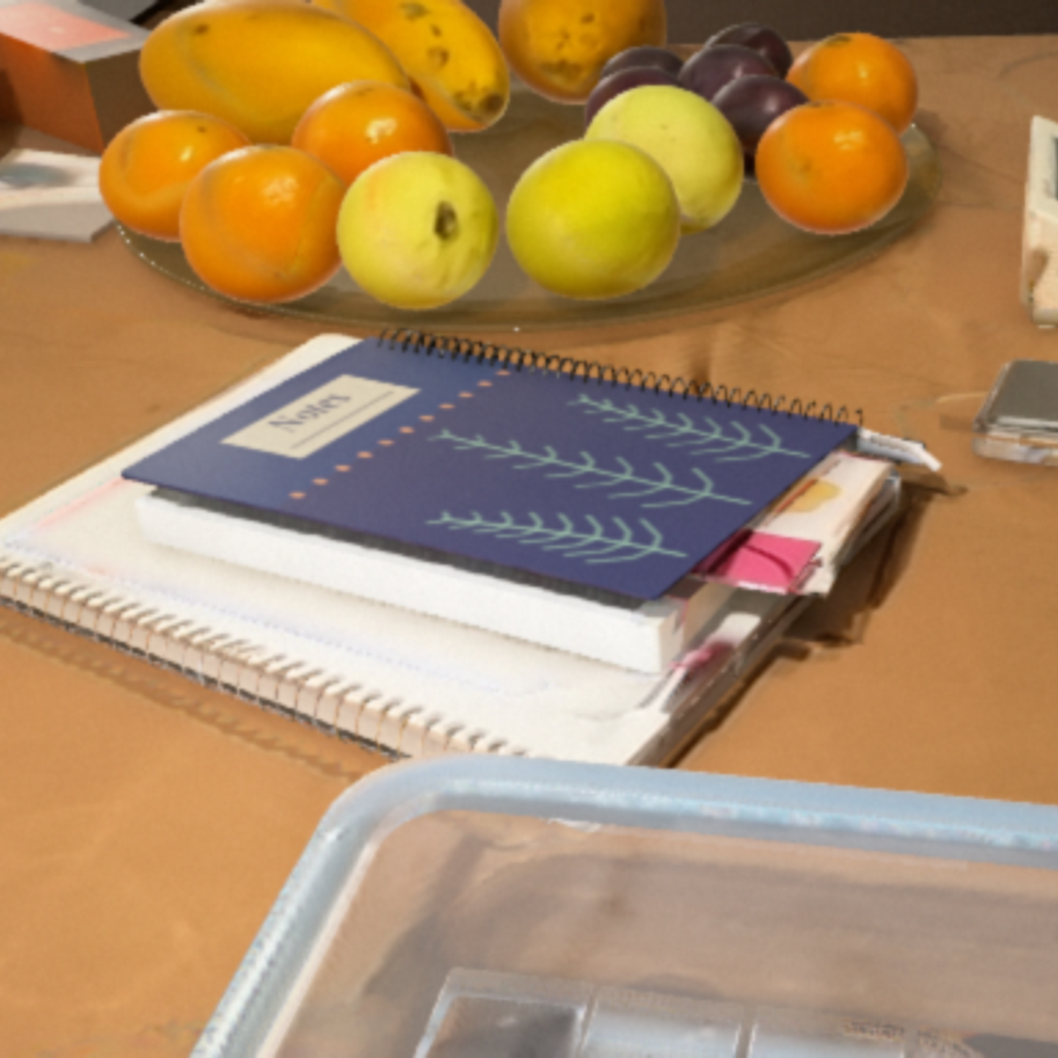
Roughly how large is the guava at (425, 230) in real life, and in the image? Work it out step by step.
Real size ~ 7.0 cm
Edge pixels: (336, 230), (498, 230)
Size in the image = 498 - 336 = 162 px
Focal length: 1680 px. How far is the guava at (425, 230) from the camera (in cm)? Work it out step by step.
Distance = focal length * real size / size in the image = 1680 * 7.0 / 162 = 72.6 cm
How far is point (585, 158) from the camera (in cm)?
71.7
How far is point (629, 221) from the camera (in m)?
0.712
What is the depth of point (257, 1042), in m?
0.323
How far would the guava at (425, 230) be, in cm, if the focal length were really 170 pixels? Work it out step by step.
Distance = focal length * real size / size in the image = 170 * 7.0 / 162 = 7.3 cm
